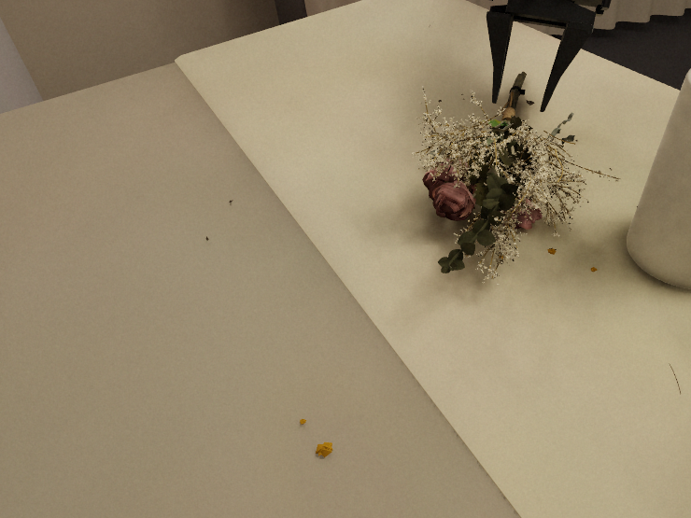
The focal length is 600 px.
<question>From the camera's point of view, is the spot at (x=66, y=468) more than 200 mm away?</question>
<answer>yep</answer>
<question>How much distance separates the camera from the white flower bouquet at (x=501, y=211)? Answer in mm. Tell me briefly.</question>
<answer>Around 421 mm.</answer>
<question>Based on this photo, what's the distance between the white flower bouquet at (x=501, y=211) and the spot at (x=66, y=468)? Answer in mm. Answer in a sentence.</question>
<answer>It comes to 323 mm.</answer>
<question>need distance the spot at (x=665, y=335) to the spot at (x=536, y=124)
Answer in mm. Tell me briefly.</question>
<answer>About 263 mm apart.</answer>
